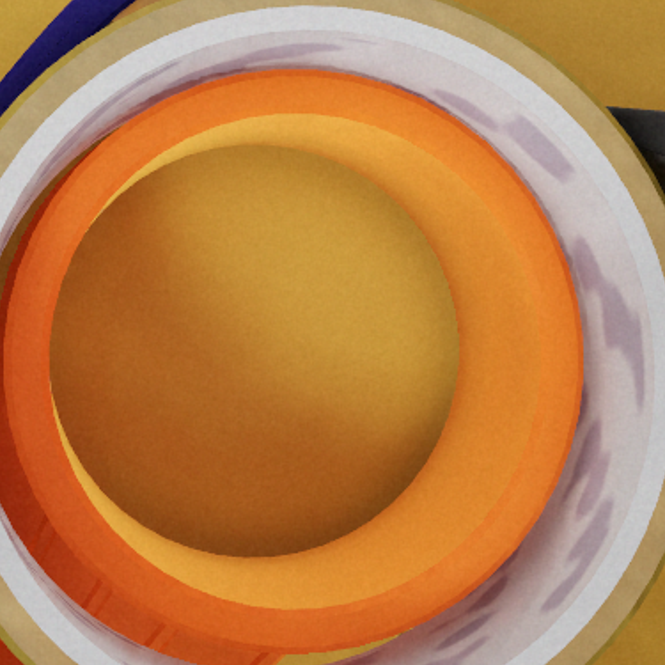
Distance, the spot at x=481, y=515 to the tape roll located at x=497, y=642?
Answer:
roughly 0.022 metres
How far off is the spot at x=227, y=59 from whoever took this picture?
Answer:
roughly 0.245 metres
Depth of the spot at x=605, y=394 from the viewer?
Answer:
roughly 0.255 metres
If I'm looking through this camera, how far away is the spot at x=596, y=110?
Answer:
roughly 0.236 metres
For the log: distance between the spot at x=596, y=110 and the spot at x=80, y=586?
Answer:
roughly 0.110 metres
